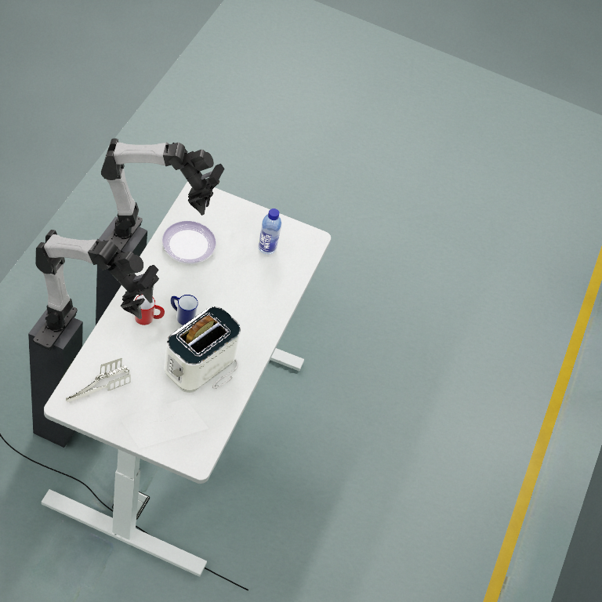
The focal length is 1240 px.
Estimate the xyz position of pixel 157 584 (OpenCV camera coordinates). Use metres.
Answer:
(-0.539, 1.061, 4.632)

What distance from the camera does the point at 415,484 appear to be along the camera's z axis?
5.06m

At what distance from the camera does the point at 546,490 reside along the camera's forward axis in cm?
513.1

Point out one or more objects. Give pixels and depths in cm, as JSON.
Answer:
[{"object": "blue mug", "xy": [186, 305], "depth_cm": 439.8}, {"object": "silver metal utensil", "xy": [103, 375], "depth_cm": 418.8}, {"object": "purple plate", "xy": [196, 244], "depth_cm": 461.4}, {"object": "blue drink bottle", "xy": [271, 226], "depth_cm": 451.4}, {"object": "toaster", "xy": [192, 357], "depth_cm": 408.7}, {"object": "white paper sheet", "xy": [162, 418], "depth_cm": 414.2}]

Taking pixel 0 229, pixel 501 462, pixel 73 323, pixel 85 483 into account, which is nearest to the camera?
pixel 73 323

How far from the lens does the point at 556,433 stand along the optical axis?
17.423 ft

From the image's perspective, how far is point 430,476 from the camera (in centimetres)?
509.1

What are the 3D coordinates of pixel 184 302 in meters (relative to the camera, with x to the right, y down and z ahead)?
(-0.413, 0.007, 4.385)

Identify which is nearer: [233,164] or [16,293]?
[16,293]

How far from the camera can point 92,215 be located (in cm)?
566.8

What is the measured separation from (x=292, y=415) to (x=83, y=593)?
1.15 metres

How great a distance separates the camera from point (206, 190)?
439.5 cm

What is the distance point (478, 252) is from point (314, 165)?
91.0 centimetres

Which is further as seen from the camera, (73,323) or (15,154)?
(15,154)

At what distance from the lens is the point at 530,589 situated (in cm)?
484.4

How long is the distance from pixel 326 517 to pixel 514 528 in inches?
30.33

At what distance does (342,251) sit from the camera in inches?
226.72

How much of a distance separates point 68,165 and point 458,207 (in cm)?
188.4
